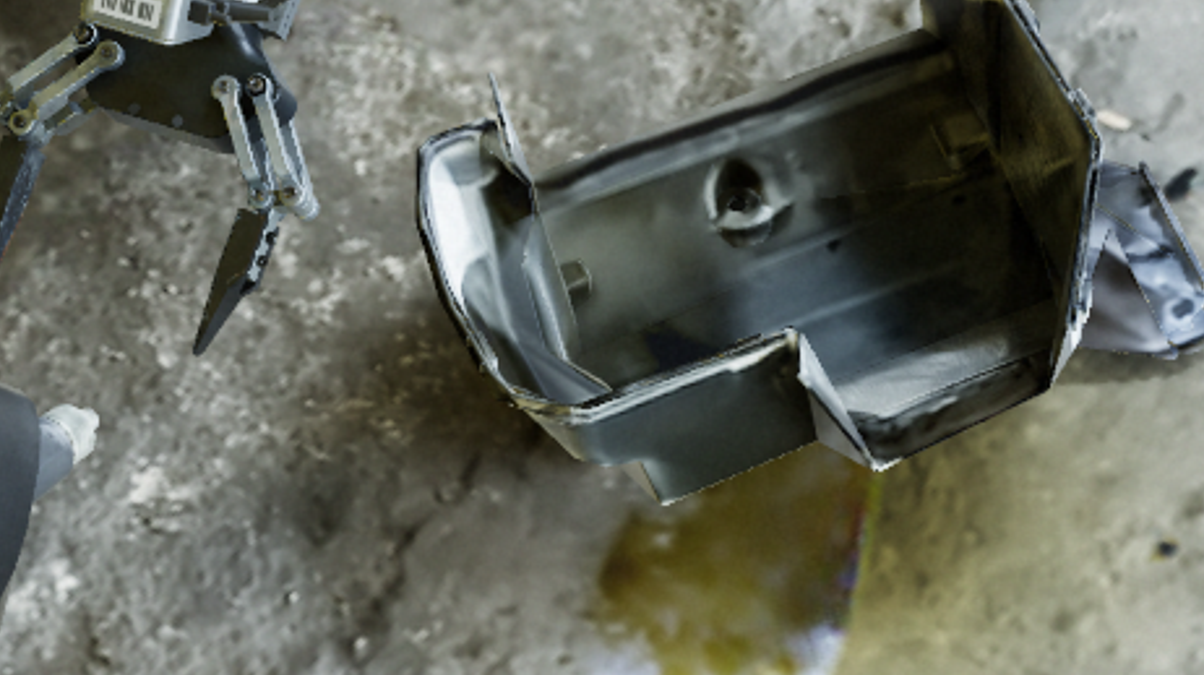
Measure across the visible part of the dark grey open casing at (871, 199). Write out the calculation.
Real size ≈ 27.8 cm
Edges: (477, 366), (1091, 107)
Size in the image = sqrt((1091 - 477)^2 + (366 - 107)^2) = 666 px
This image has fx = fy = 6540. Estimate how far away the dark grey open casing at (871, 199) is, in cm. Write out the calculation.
Distance = focal length * real size / size in the image = 6540 * 27.8 / 666 = 273.0 cm
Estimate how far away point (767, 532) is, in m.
2.78
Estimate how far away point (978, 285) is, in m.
2.84
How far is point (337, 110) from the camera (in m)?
2.91
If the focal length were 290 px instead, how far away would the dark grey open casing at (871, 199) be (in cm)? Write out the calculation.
Distance = focal length * real size / size in the image = 290 * 27.8 / 666 = 12.1 cm
